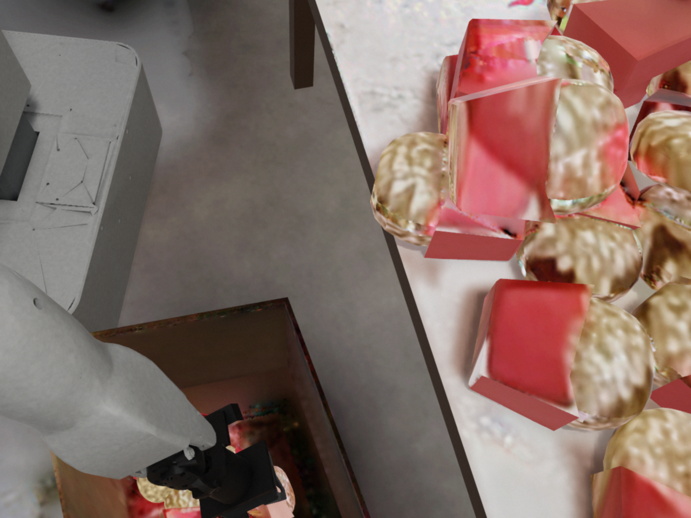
| the ornament located at <534, 326> aperture needed | 9.3 cm |
| the ornament located at <534, 326> distance from lens | 34.7 cm |
